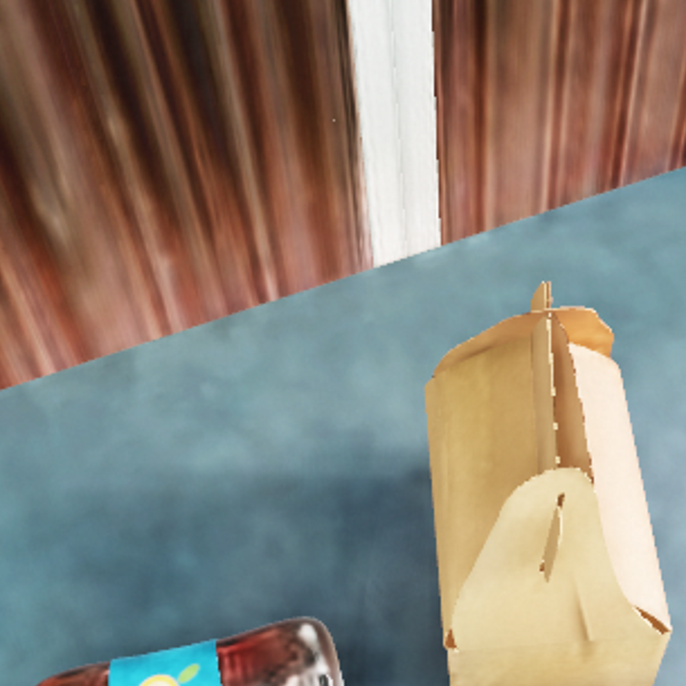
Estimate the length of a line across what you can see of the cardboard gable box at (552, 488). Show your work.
Real span ≈ 8.2 cm
Edges: (434, 498), (640, 481)
Apparent span = √((640 − 434)² + (498 − 481)²) = 207 px
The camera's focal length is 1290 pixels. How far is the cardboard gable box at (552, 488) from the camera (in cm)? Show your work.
Distance from the camera = focal length × real span / apparent span = 1290 × 8.2 / 207 = 51.1 cm
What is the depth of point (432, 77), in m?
0.952
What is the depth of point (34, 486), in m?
0.619
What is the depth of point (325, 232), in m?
1.048
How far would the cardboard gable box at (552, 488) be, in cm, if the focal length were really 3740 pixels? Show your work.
Distance from the camera = focal length × real span / apparent span = 3740 × 8.2 / 207 = 148.2 cm
